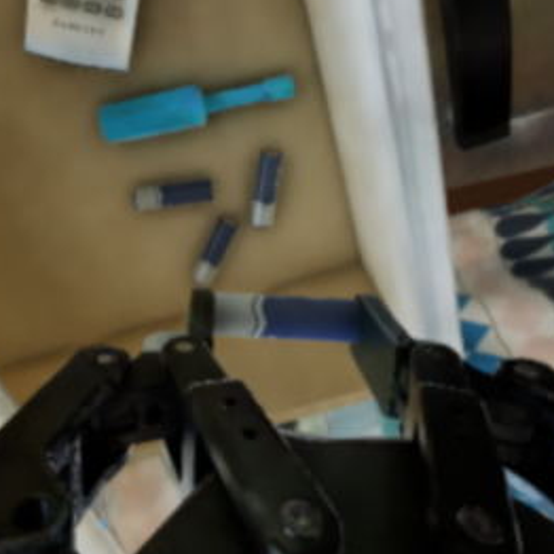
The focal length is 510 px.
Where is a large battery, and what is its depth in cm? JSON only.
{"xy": [305, 326], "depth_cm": 16.1}
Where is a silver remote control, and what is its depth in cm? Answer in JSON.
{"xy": [89, 30], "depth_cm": 24.4}
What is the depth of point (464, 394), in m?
0.101
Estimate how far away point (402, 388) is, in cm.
13.3
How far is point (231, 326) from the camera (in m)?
0.162
